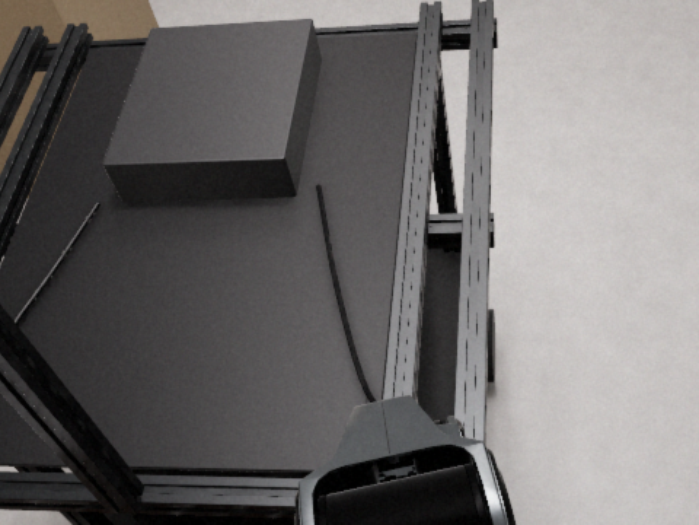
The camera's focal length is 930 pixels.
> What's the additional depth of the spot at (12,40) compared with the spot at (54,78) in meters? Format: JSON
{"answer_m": 0.6}
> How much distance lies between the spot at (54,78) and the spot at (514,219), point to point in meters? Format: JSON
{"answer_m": 1.1}
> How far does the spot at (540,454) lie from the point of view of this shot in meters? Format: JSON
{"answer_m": 1.7}
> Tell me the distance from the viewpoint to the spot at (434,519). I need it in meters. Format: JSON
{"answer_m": 0.4}
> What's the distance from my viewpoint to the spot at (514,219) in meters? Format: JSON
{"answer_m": 2.0}
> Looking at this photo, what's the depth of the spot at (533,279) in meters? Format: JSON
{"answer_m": 1.9}
